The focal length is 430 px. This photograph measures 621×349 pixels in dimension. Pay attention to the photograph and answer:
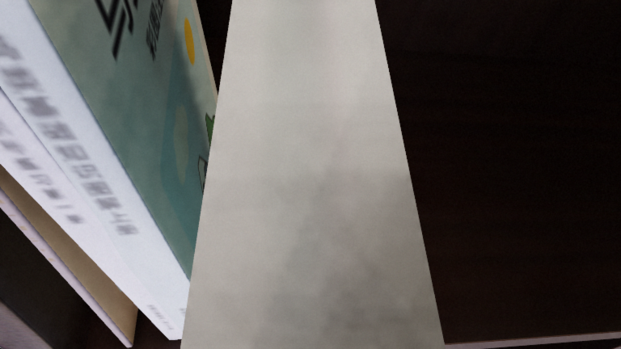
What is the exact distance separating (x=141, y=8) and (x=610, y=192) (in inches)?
14.96

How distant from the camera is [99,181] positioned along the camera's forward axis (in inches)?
4.42

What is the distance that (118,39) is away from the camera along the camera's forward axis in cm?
11.5

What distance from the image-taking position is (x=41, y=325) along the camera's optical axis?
0.556 ft

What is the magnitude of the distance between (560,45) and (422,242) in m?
0.495

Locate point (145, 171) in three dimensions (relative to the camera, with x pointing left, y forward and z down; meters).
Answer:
(0.049, 0.127, -0.001)

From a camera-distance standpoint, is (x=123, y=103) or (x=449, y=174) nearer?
(x=123, y=103)

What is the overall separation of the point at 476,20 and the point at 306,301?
17.02 inches

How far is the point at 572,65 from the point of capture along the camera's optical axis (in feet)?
1.507

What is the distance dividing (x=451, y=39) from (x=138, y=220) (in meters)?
0.377

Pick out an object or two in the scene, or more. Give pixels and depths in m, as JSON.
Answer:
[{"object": "book", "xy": [22, 144], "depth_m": 0.097}]

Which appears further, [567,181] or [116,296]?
[567,181]

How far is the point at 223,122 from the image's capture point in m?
0.047

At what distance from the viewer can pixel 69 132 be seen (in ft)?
0.317

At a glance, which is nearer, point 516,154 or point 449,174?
point 449,174

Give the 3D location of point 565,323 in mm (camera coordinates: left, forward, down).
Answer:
(-166, 282, 97)

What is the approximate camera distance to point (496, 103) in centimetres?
40.2

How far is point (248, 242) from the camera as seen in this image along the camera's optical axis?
1.50 inches
